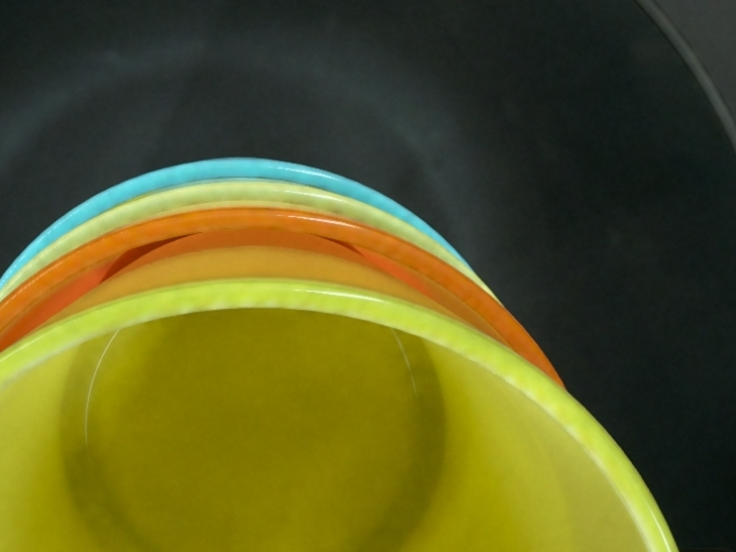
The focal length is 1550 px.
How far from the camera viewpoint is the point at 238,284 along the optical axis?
12.4cm

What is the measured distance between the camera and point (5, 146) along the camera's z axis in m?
0.274

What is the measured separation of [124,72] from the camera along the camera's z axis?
274 mm

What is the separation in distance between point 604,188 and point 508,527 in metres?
0.097

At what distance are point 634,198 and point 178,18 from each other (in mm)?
84

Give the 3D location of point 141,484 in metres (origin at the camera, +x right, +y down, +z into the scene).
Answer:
(-0.031, 0.029, 0.212)

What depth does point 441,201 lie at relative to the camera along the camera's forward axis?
0.933 ft

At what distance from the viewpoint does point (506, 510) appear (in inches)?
7.25

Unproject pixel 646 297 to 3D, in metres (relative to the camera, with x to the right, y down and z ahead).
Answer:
(0.047, 0.004, 0.266)

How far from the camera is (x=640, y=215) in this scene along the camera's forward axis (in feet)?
0.857

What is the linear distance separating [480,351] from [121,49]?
161 mm

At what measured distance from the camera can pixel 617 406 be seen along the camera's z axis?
27.4 centimetres

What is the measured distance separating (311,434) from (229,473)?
0.013 metres

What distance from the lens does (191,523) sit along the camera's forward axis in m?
0.214

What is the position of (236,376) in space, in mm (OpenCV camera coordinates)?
(-18, 14, 210)

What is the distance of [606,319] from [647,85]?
0.051 metres

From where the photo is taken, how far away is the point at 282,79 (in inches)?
10.92

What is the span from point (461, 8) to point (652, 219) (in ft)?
0.154
